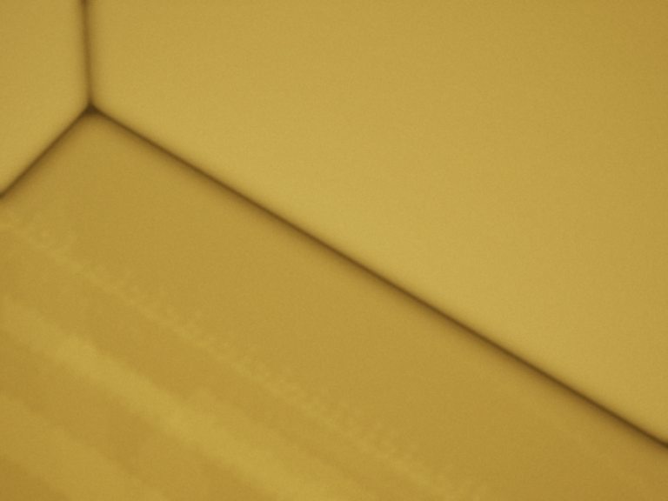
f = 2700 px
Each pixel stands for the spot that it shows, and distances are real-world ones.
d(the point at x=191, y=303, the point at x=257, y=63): 4.8 cm
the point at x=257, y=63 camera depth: 47.0 cm
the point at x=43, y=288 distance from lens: 48.9 cm
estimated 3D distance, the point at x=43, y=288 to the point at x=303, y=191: 5.0 cm
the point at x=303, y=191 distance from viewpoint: 49.0 cm
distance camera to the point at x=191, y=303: 48.9 cm
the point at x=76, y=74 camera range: 50.3 cm
